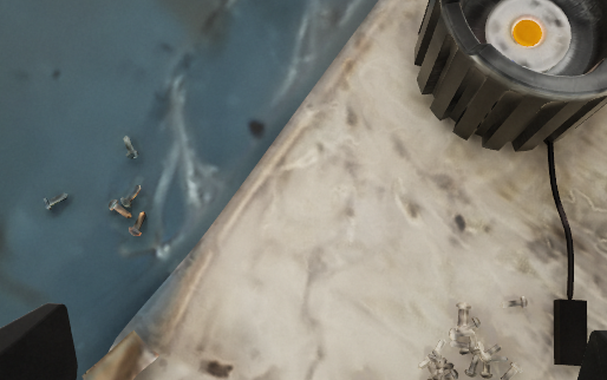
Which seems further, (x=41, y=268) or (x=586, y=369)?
(x=41, y=268)

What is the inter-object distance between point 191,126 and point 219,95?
1.4cm

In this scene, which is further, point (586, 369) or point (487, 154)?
point (487, 154)

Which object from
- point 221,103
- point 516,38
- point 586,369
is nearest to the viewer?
point 586,369

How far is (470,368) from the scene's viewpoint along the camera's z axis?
0.22 m

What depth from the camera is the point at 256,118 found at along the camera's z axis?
0.24 meters

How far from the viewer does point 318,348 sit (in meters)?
0.22

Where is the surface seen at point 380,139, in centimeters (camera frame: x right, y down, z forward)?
(2.4, -1.6, 23.5)

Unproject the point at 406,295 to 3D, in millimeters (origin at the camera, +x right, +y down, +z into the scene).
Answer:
(31, 32, 224)

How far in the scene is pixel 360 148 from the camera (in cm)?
23.4

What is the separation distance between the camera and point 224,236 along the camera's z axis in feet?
0.75

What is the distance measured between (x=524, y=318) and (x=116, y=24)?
162mm

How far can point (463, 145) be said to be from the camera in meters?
0.23

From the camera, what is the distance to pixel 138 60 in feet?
0.80

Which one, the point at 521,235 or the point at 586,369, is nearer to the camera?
the point at 586,369

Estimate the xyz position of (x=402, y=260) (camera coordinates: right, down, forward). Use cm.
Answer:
(3.0, 2.2, 22.6)

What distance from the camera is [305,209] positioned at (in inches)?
9.06

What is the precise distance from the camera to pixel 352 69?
0.24 meters

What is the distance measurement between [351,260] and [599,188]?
0.08 meters

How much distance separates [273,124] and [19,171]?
0.08 m

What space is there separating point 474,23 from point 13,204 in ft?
0.50

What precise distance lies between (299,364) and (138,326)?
4.9cm

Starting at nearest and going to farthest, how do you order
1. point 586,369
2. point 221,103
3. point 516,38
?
point 586,369 → point 516,38 → point 221,103
